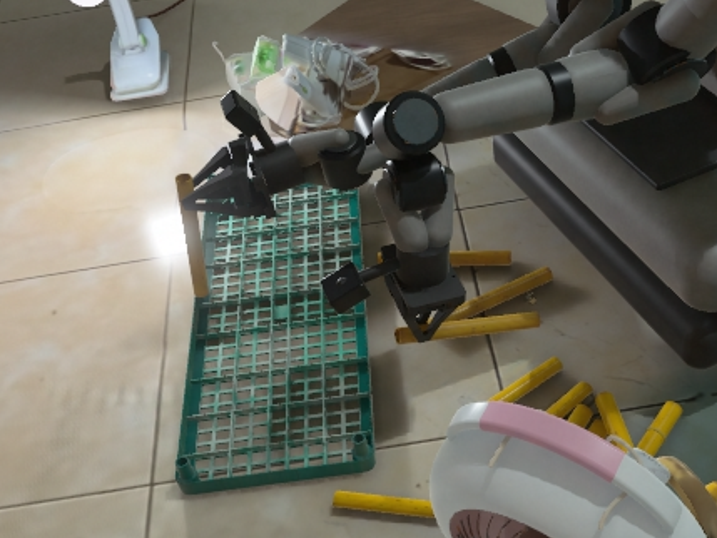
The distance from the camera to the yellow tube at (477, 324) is 126 cm.
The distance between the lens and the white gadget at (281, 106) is 169 cm.
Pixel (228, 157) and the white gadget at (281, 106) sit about 40 cm from each other.
